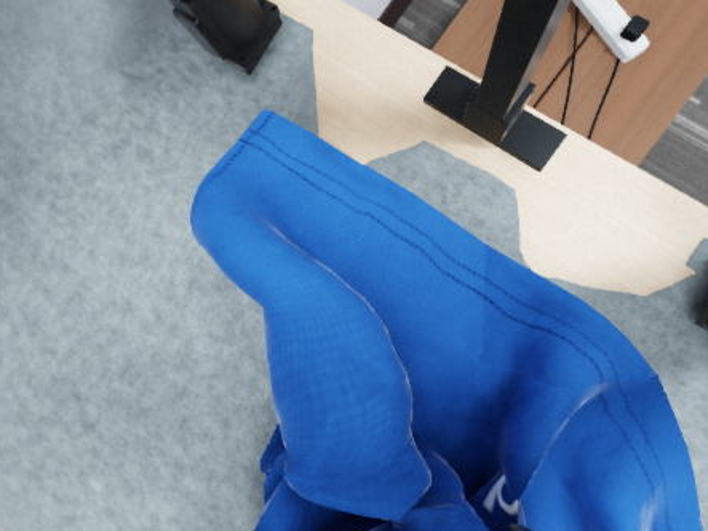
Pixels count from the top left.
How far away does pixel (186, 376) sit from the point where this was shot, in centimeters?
~32.3 cm
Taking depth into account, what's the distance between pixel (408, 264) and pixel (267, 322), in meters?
~0.049 m
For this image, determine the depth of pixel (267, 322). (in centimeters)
~8.9 cm
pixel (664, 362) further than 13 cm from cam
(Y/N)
Y
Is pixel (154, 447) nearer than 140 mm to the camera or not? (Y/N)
N
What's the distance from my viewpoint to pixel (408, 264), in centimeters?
~10.8 cm
